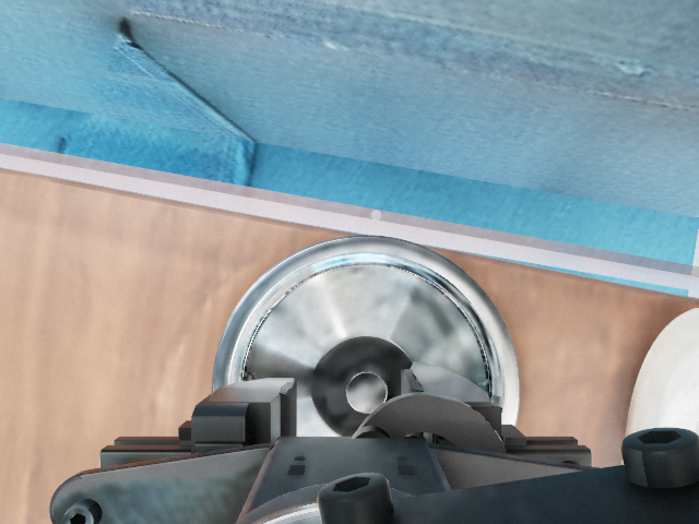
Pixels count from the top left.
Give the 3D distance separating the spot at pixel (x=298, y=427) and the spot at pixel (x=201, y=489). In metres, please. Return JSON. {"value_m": 0.088}
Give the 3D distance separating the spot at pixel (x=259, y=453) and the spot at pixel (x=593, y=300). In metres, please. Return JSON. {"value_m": 0.134}
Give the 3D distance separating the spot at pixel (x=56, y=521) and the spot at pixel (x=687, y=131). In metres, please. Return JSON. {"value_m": 0.347}
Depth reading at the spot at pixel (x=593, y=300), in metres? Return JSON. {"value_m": 0.191}
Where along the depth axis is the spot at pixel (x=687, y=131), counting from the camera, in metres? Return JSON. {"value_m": 0.322}
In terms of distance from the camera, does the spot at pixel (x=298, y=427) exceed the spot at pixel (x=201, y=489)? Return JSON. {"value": true}
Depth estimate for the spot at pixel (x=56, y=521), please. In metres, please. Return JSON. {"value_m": 0.100}
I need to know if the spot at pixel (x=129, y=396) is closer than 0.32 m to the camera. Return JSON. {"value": true}
